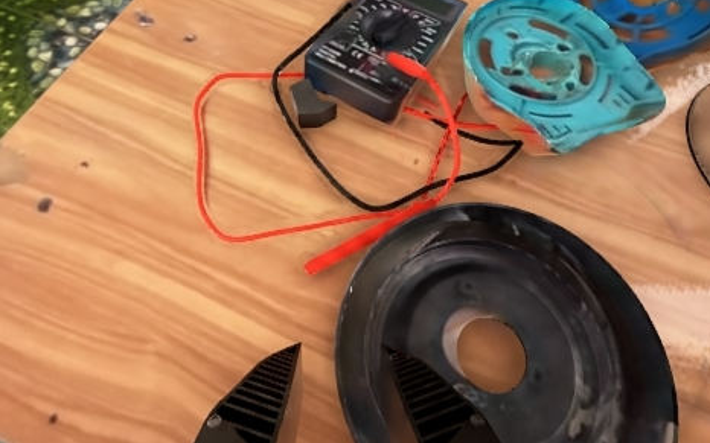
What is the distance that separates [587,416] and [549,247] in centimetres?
8.6

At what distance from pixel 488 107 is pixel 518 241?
0.288 ft

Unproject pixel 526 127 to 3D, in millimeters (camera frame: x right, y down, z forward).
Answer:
(104, -58, 208)

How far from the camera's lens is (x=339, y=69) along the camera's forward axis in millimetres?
214

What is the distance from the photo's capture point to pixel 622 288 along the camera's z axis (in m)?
0.174

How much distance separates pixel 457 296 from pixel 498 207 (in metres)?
0.053

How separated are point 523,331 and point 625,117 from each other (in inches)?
6.59

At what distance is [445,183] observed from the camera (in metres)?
0.208

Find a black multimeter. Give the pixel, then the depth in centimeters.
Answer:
(427, 20), 24.0 centimeters

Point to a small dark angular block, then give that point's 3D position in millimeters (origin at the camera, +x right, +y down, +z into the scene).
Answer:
(320, 113), at (-23, -71, 212)

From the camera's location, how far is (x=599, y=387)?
17.2cm

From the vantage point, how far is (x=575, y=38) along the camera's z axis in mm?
256

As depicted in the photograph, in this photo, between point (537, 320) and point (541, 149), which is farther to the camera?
point (541, 149)

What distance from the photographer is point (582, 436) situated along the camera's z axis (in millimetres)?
163

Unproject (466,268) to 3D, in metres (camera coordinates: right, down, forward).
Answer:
(0.061, 0.026, 0.182)

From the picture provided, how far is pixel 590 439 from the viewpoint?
162 millimetres

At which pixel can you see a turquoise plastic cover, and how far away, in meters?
(541, 55), 0.236 meters

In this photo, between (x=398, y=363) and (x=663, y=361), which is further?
(x=663, y=361)

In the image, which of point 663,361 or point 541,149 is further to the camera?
point 541,149

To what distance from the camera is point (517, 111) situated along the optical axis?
0.737 feet
